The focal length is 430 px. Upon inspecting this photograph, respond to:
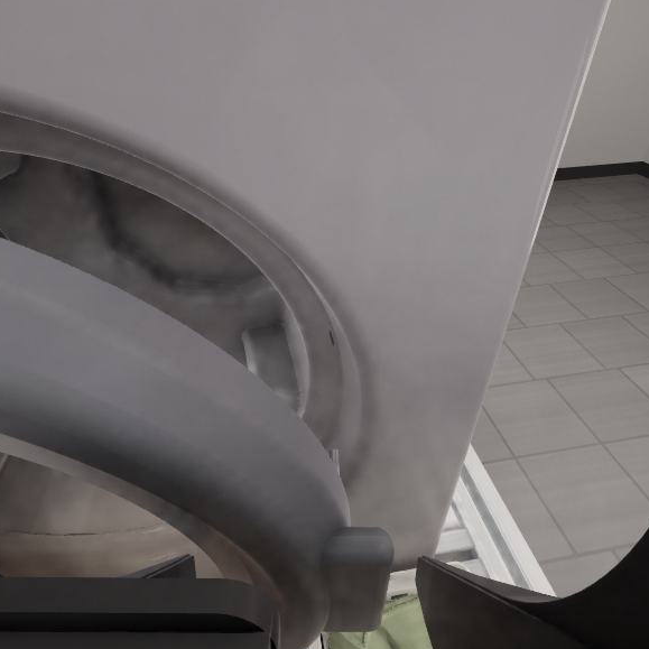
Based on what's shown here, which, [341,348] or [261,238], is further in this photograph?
[341,348]

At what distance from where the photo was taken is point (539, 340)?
6.059ft

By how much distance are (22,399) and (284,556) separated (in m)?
0.066

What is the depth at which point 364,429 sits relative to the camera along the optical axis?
184 millimetres

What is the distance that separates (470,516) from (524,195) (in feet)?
0.895

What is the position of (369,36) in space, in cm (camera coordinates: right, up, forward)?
(1.0, 6.4, 9.4)

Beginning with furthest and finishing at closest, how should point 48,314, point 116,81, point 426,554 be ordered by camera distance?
point 426,554, point 116,81, point 48,314

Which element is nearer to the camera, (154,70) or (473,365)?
(154,70)

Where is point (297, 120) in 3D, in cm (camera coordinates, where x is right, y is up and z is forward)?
(-0.7, 4.9, 10.2)

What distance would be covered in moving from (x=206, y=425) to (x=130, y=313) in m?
0.026

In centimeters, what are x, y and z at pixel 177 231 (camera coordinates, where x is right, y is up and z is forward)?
(-8.2, 5.2, 23.5)

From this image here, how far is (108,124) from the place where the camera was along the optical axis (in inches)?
3.75

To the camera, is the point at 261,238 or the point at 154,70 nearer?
the point at 154,70

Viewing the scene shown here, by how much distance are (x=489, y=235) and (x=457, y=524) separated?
26.1cm

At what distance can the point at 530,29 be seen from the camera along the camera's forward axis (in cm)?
10.0

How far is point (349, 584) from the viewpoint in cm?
11.5

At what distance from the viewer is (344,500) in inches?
4.83

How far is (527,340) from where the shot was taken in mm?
1847

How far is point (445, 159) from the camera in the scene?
11.5 centimetres

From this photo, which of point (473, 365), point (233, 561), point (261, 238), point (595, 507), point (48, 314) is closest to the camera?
point (48, 314)

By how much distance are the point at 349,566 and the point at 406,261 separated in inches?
3.39

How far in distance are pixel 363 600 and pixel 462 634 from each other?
0.092ft

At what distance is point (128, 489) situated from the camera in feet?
0.314
